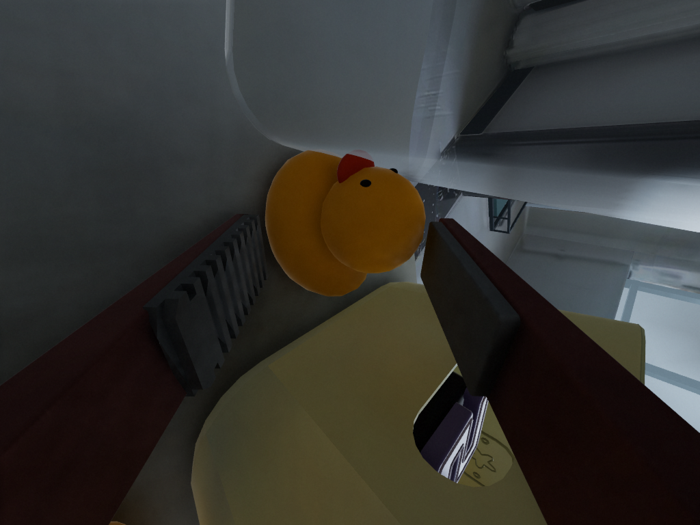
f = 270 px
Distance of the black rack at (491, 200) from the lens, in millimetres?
It's about 1515 millimetres away.
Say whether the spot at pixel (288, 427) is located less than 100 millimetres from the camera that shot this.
yes
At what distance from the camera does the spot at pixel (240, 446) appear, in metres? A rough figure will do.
Somewhere near 0.07 metres.
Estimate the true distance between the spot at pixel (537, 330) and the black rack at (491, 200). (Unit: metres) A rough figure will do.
Around 1.71 metres, point to point.
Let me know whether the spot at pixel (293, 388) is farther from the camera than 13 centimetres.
no
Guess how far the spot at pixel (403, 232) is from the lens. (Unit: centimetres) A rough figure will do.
7 centimetres or so.
